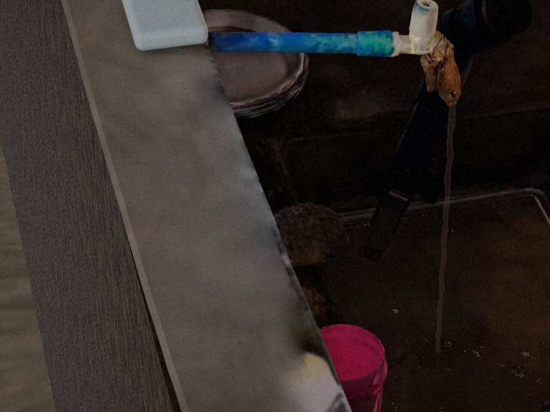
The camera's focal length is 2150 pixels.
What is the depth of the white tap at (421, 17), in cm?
232.2
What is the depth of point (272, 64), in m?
2.80
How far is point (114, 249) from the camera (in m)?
2.09
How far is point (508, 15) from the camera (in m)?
2.56
